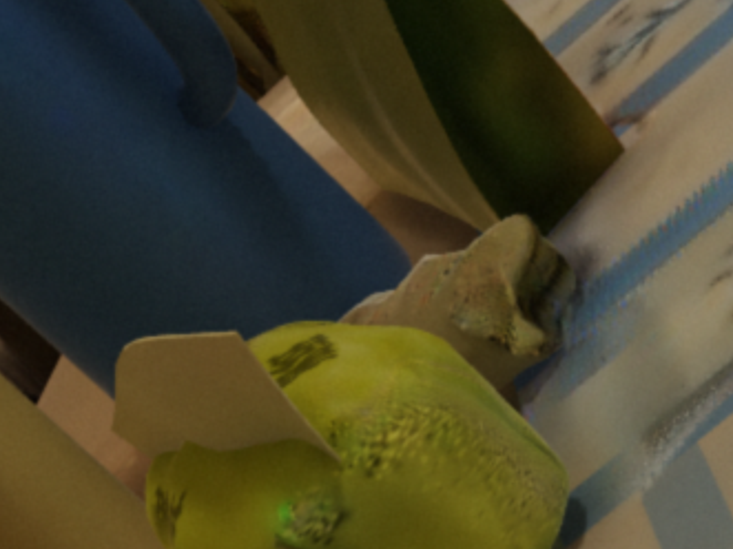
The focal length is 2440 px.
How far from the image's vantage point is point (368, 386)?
0.743 m

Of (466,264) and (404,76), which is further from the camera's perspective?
(404,76)

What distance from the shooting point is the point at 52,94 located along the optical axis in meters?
0.918

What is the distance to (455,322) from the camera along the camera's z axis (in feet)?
2.802

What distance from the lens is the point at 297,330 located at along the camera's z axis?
802mm

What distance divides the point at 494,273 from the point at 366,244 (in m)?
0.145

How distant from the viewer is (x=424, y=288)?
0.885 m

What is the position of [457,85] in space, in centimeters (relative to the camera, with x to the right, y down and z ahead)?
(3.4, -7.1, 92.2)

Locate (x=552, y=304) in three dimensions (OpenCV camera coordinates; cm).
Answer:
(6.6, 1.1, 87.5)

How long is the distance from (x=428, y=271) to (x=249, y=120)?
0.122 metres

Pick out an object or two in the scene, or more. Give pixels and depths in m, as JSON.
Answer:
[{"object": "blue vacuum flask", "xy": [32, 116], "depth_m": 0.917}, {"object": "yellow-green tissue pack", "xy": [395, 446], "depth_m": 0.731}]

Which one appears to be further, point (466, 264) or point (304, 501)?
point (466, 264)

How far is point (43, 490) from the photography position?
35.80 inches

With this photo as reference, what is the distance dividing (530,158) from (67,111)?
17.7cm

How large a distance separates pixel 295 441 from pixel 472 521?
59 mm

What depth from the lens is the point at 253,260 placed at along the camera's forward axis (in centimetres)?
95.6

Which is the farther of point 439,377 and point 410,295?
point 410,295

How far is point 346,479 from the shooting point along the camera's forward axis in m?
0.731
